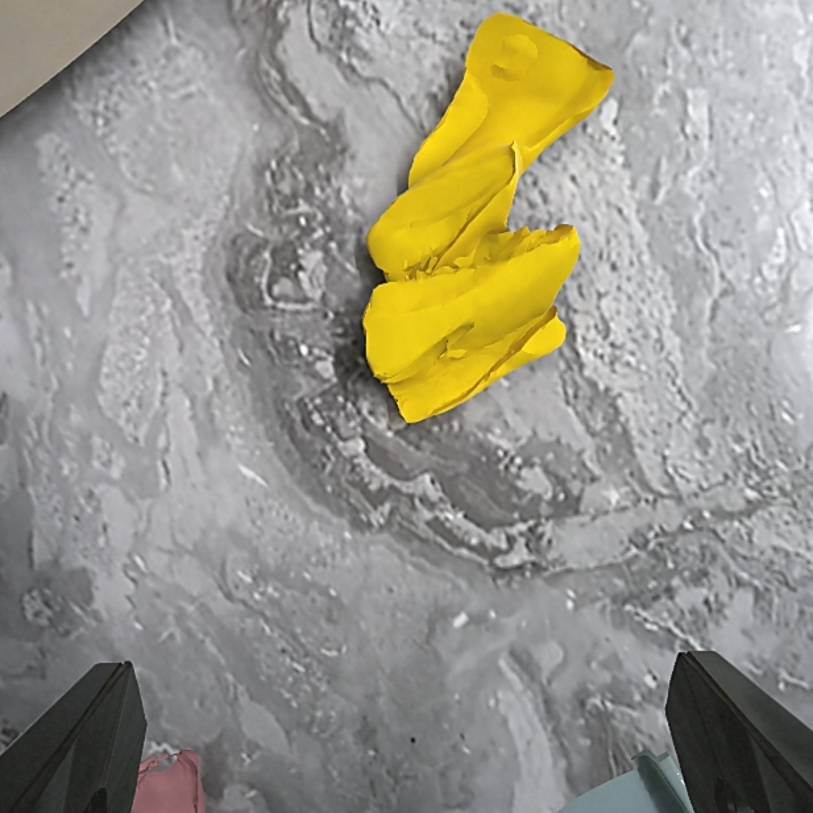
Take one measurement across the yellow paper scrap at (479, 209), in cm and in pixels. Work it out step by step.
Actual size ≈ 8.8 cm
Endpoints: (441, 413), (516, 16)
Size in pixels = √((516 - 441)² + (413 - 16)²) = 404 px
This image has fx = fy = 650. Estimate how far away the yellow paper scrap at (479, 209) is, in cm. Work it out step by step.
Depth = focal length × actual size / size in pixels = 650 × 8.8 / 404 = 14.2 cm
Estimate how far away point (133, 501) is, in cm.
16.2
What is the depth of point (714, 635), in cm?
14.5
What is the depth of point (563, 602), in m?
0.149
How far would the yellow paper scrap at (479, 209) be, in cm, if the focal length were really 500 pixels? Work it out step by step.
Depth = focal length × actual size / size in pixels = 500 × 8.8 / 404 = 10.9 cm
